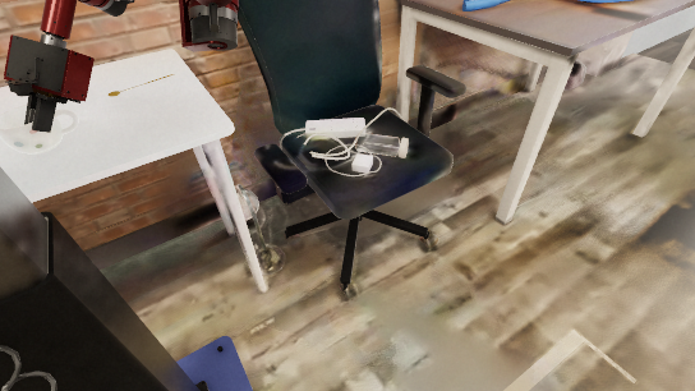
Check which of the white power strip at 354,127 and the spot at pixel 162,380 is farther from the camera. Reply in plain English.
The white power strip at 354,127, by depth.

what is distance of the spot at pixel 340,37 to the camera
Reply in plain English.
That's 126.5 cm.

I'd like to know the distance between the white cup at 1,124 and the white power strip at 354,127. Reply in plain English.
Somewhere around 92.4 cm.

